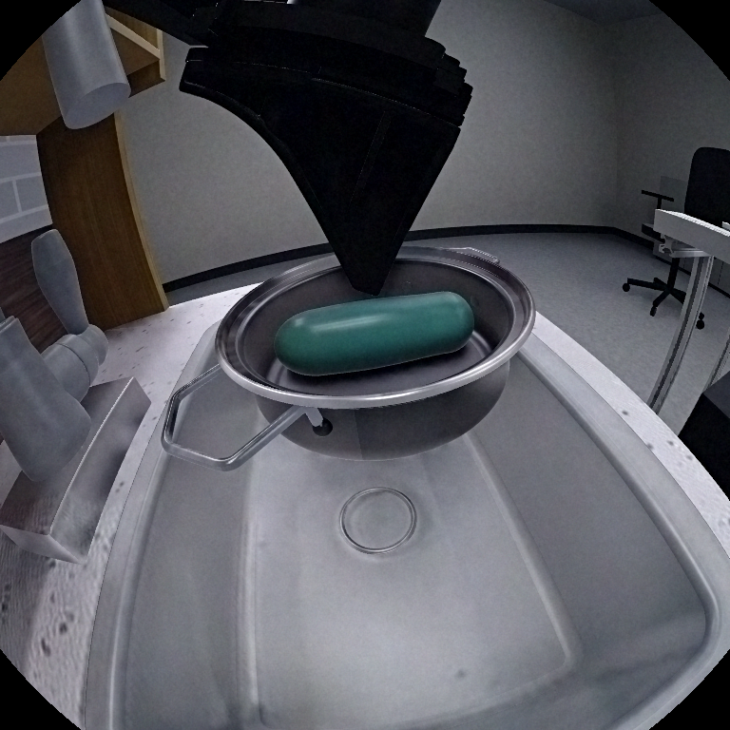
(1) How far apart, point to point, are the surface at (273,397) and the tap lever at (56,280)? Round it. Answer in a sentence.
Solution: A straight line from the surface at (273,397) to the tap lever at (56,280) would be 0.13 metres long.
(2) Estimate the camera's range to the tap lever at (56,280). Round it. Answer in a sentence.
Solution: The estimated depth of the tap lever at (56,280) from the camera is 0.09 metres.
(3) In terms of distance to the camera, which is greater: the surface at (121,314) or the tap spout at (118,104)? Answer in a sentence.
Solution: Of the surface at (121,314) and the tap spout at (118,104), the more distant from the viewpoint is the surface at (121,314).
